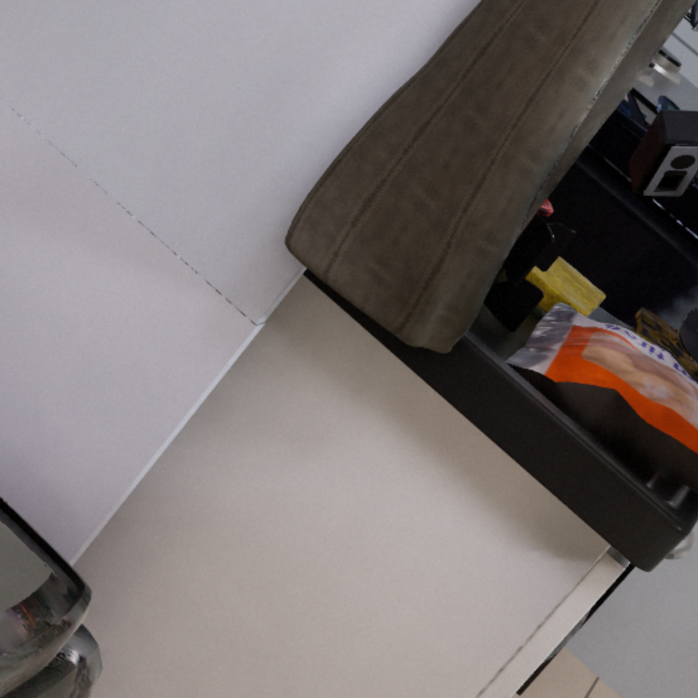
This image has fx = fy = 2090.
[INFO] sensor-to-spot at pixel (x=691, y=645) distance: 3.22 meters.
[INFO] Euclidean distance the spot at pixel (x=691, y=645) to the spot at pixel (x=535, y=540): 2.08 meters.
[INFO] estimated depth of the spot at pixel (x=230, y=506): 1.26 meters.
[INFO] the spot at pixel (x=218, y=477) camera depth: 1.26 meters.
